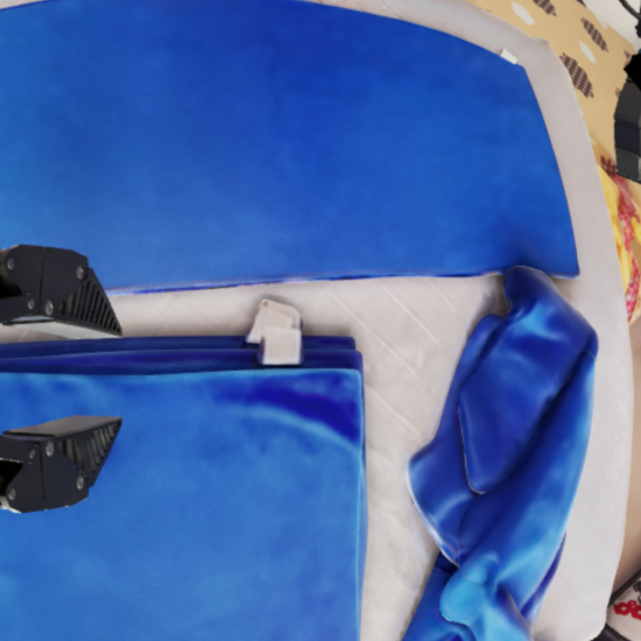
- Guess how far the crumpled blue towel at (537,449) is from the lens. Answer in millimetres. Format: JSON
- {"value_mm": 316}
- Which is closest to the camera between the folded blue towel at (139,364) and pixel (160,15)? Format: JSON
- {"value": "folded blue towel at (139,364)"}
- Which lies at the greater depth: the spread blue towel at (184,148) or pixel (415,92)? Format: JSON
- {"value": "pixel (415,92)"}
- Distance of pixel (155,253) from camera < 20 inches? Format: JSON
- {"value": true}
